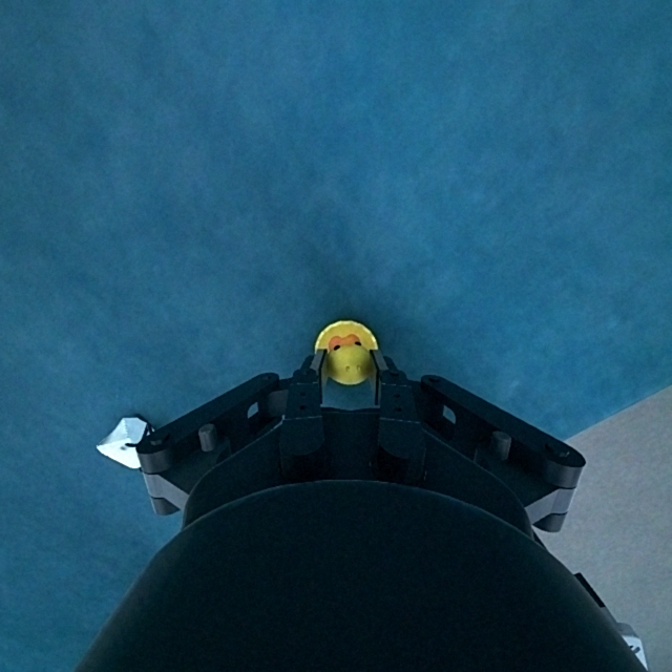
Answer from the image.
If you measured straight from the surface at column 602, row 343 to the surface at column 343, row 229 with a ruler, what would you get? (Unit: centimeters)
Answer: 22.1 cm
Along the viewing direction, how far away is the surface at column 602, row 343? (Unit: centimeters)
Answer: 17.8 cm
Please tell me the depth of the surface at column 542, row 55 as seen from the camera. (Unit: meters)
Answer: 0.134 m
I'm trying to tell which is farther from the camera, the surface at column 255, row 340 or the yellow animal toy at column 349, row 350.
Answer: the surface at column 255, row 340
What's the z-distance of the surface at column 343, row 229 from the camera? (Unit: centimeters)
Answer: 16.6 cm
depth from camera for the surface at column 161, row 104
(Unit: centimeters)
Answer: 15.1 cm
